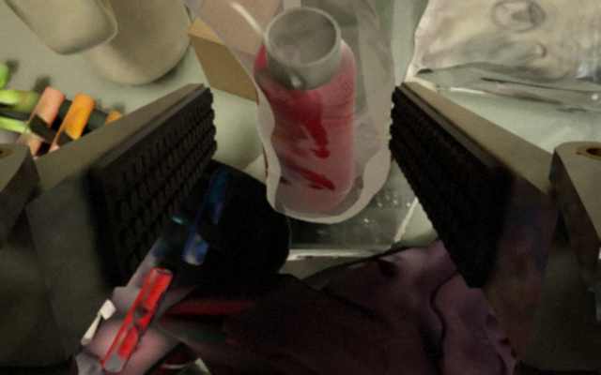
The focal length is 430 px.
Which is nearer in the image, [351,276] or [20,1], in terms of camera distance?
[20,1]

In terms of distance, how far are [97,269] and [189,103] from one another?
0.175 ft

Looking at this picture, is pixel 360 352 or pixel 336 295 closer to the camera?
pixel 360 352

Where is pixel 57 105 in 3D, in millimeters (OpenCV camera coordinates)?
(-138, -47, 246)

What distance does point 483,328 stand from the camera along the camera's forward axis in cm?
20.3

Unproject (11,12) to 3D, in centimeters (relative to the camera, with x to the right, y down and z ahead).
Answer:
(-21.8, -13.2, 32.8)

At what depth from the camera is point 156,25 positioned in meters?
0.267

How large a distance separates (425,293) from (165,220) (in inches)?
7.09

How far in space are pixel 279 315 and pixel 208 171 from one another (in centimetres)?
8.9

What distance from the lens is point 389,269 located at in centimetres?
23.8

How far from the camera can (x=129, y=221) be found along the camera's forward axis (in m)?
0.071

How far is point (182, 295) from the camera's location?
24.9 cm

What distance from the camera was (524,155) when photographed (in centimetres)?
6.3

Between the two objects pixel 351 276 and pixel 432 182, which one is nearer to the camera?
pixel 432 182

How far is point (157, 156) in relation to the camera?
0.084m

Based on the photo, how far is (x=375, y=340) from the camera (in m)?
0.199

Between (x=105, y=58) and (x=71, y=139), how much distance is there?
0.062 meters

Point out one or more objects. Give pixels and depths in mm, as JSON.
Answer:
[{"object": "orange bar", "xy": [72, 127], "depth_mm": 240}, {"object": "dark blue bar", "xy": [216, 189], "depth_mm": 224}, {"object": "salmon-pink bar", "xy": [42, 112], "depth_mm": 243}, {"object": "bright red bar", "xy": [149, 291], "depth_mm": 230}]
